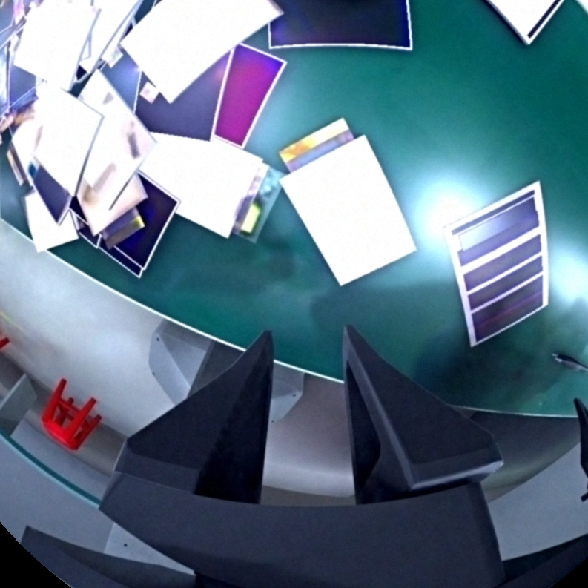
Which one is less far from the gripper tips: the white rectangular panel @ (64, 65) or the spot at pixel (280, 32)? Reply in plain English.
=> Closer one's the spot at pixel (280, 32).
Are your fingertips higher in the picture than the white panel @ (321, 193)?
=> No.
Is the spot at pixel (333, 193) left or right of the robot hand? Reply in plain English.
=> Going by the photo, right.
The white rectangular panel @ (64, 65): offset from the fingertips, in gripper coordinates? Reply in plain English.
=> The fingertips will meet the white rectangular panel @ (64, 65) after a gripper-frame move of 123 mm to the left, 132 mm up and 29 mm forward.
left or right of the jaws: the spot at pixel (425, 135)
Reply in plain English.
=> My answer: right.
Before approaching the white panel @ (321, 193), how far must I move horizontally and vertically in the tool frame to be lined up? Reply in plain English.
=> The gripper should go 6 mm to the right and 49 mm up.
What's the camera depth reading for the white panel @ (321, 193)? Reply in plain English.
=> Depth: 128 mm.
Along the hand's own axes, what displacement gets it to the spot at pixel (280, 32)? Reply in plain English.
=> Using the gripper's own axes, the move from the fingertips to the spot at pixel (280, 32) is 12 mm to the left, 125 mm up and 46 mm forward.
